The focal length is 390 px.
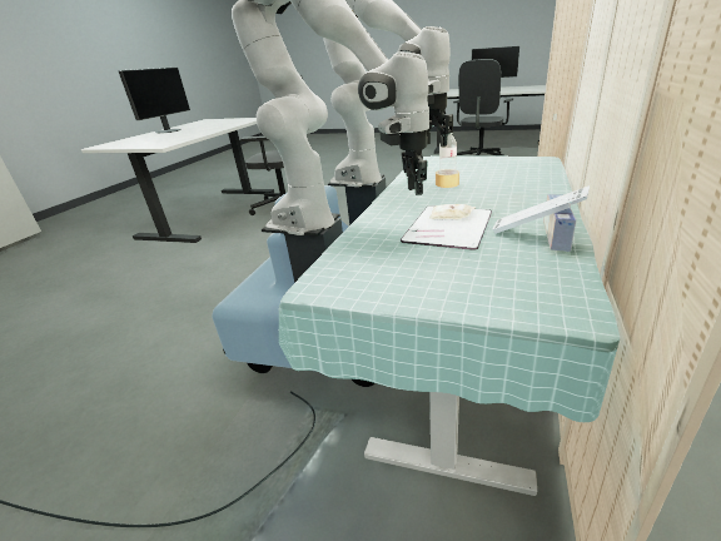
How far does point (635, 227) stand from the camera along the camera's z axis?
70.8cm

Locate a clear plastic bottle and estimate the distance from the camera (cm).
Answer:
[446, 159], 147.6 cm

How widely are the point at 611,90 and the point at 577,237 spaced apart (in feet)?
1.340

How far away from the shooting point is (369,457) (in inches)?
51.75

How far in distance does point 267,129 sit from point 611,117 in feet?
3.022

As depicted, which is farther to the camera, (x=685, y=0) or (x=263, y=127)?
(x=263, y=127)

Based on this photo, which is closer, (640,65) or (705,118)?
(705,118)

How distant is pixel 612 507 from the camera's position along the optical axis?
72.9 cm

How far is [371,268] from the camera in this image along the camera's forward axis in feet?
3.246

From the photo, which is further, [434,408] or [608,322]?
[434,408]

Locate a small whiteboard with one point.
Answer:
(480, 218)

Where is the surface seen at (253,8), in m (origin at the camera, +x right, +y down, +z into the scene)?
(-0.269, -0.670, 1.015)

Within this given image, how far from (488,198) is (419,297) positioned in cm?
69.3

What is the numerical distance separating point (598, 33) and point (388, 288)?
114.0 centimetres

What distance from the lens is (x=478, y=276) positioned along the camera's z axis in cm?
90.1

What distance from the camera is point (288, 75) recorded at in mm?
1079

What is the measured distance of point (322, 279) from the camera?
964 mm

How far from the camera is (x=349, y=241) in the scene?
115.2 cm

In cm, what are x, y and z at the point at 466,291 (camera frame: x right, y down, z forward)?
(24.1, 4.7, 85.1)
